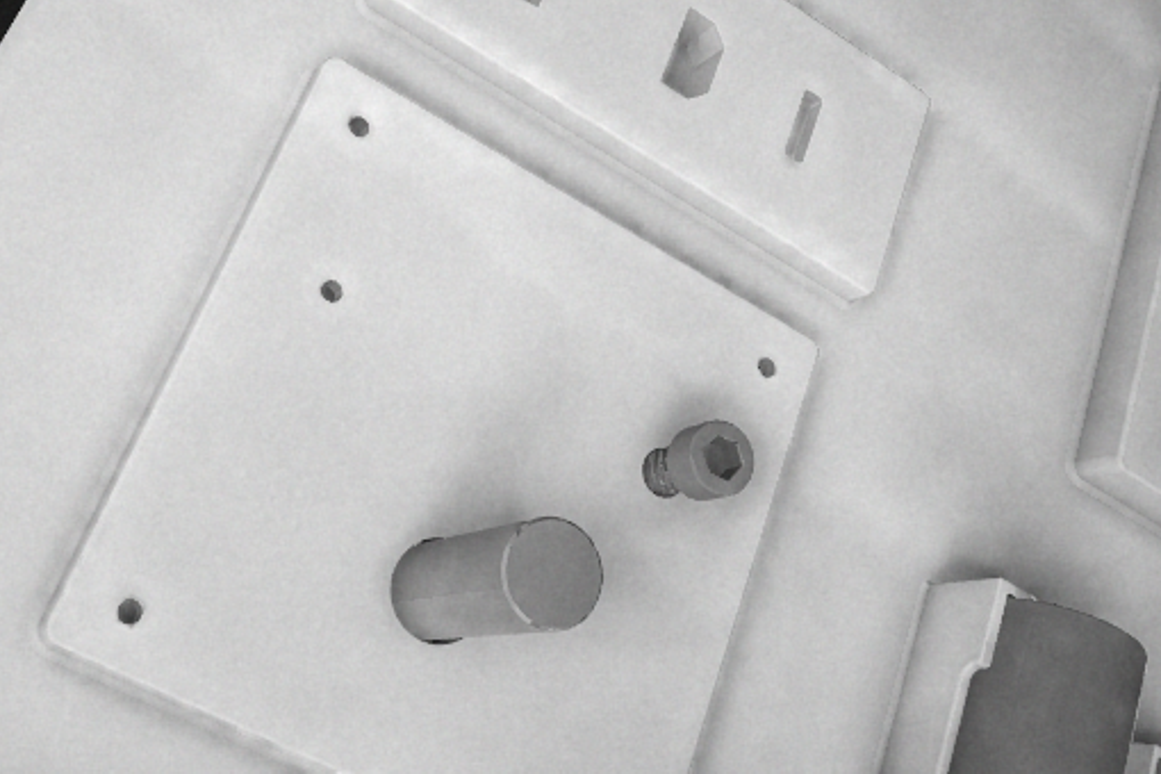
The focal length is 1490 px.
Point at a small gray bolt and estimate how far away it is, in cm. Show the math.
Position in the image: (706, 463)
Edges: (697, 426), (697, 500)
Size in the image = 500 - 426 = 74 px
Real size: about 1.3 cm
Distance from the camera = focal length * real size / size in the image = 1490 * 1.3 / 74 = 26.2 cm
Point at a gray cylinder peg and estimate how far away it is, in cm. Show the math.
Position in the image: (542, 561)
Edges: (493, 528), (500, 635)
Size in the image = sqrt((500 - 493)^2 + (635 - 528)^2) = 107 px
Real size: about 1.6 cm
Distance from the camera = focal length * real size / size in the image = 1490 * 1.6 / 107 = 22.3 cm
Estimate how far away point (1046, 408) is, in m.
0.32
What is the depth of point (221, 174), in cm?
25.5
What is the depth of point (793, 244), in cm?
29.2
